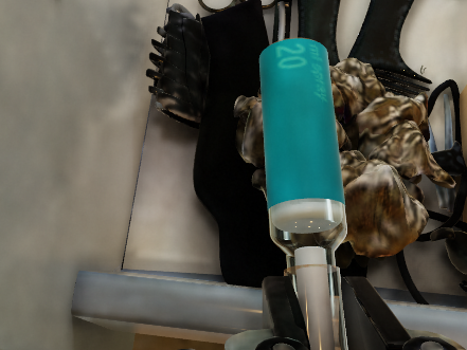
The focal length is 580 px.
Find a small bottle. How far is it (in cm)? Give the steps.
Pixel: (304, 175)
Edges: (268, 214), (344, 208)
Span in the image = √((344 − 268)² + (214 − 208)²) = 76 px
Actual span ≈ 2.2 cm
Depth = focal length × actual span ÷ span in the image = 580 × 2.2 ÷ 76 = 16.8 cm
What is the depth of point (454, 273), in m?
0.277
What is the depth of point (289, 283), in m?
0.156
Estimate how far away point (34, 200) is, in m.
0.184
